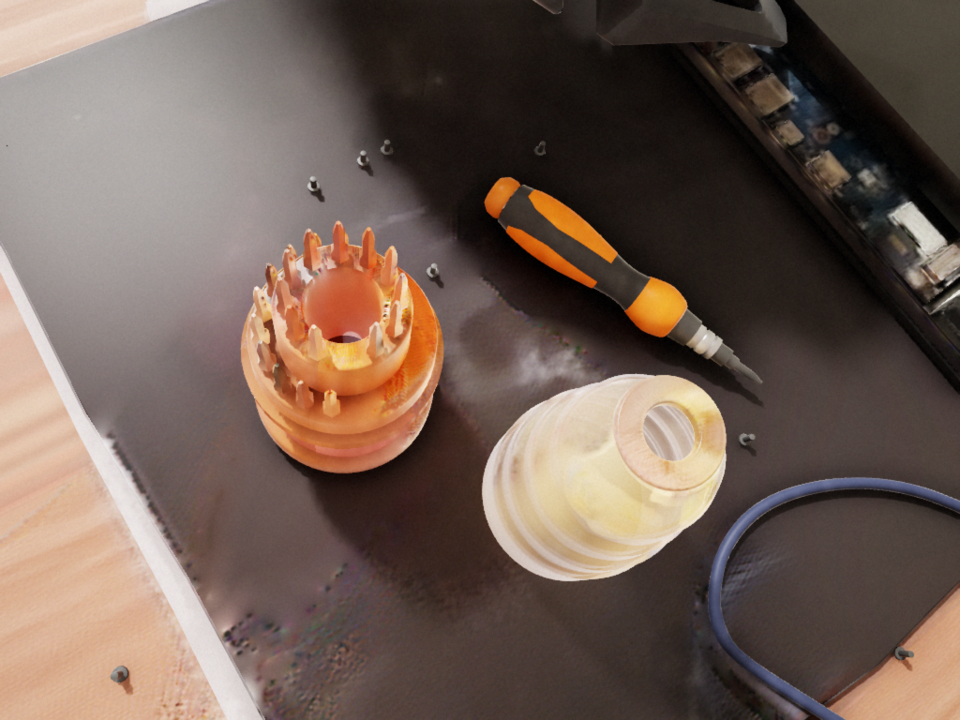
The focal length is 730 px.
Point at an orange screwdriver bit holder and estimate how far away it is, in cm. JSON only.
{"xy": [327, 394], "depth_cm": 16.1}
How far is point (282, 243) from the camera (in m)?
0.239
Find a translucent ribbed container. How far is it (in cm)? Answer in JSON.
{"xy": [637, 447], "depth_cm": 14.8}
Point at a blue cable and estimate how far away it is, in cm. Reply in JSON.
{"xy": [817, 706], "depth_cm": 21.5}
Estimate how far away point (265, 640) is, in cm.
20.1
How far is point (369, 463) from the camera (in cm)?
21.3
